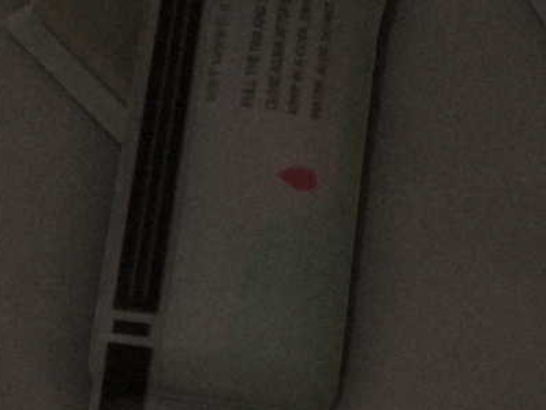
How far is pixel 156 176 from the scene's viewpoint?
0.372 metres

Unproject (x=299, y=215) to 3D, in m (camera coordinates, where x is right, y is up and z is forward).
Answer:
(0.005, -0.002, 0.373)

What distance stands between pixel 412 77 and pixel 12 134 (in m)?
0.074

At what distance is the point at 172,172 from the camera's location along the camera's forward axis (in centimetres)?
37.3

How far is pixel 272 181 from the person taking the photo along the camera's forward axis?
1.226 ft

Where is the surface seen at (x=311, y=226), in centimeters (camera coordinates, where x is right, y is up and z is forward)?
(0.7, -0.4, 37.3)

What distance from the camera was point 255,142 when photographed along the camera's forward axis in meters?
0.376

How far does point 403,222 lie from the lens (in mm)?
391

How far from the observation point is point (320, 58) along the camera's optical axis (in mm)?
385

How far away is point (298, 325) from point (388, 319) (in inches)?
0.92

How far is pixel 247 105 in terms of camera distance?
1.242ft

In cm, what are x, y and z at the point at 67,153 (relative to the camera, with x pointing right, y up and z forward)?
(-3.7, 0.9, 39.6)

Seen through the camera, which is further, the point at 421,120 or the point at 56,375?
the point at 421,120

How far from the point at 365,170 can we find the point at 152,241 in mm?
48

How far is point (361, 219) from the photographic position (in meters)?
0.391

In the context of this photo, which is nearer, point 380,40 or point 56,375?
point 56,375

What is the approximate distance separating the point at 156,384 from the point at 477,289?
0.200ft

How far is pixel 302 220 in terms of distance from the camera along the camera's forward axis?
1.222 ft

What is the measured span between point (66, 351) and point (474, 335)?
71mm

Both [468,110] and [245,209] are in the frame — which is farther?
[468,110]
